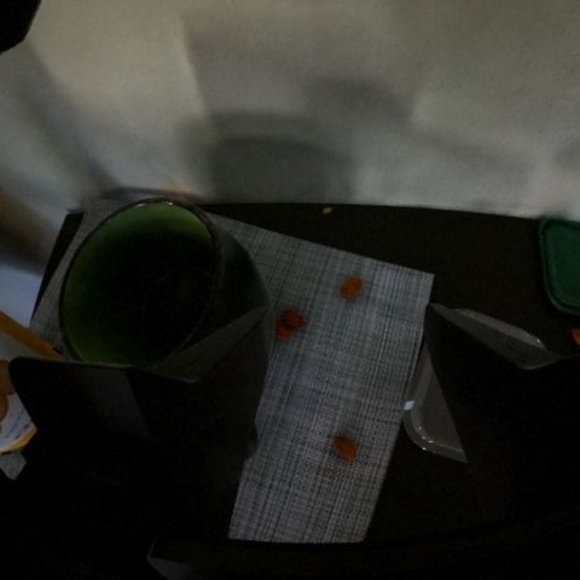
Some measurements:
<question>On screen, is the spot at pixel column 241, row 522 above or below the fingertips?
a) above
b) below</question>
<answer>b</answer>
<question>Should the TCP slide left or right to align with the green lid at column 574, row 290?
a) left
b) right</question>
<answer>b</answer>
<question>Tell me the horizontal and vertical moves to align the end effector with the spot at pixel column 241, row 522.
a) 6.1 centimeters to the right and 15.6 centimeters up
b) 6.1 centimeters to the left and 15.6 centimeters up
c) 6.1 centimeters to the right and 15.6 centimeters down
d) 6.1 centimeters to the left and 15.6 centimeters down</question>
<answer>d</answer>
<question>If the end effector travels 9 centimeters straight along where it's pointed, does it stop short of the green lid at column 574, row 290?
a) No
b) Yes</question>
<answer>b</answer>
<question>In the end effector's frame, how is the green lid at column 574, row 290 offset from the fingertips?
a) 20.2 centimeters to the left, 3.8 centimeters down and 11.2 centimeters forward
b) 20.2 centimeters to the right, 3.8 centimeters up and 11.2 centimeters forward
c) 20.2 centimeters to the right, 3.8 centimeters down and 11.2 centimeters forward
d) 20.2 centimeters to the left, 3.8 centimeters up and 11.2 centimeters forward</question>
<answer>c</answer>
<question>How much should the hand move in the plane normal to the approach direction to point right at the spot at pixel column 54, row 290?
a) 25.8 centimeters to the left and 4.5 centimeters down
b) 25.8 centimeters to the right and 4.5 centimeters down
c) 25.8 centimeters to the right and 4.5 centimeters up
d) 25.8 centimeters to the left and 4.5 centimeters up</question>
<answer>a</answer>
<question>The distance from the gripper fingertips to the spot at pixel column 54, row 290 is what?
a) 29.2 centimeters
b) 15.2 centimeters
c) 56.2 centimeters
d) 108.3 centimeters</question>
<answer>a</answer>
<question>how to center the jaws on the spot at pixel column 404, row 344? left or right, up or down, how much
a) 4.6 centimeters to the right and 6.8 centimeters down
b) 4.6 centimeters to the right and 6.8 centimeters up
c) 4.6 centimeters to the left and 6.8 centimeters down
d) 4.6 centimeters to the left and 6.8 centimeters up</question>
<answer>a</answer>
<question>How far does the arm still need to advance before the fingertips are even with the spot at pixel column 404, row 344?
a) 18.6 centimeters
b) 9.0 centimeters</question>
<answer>b</answer>
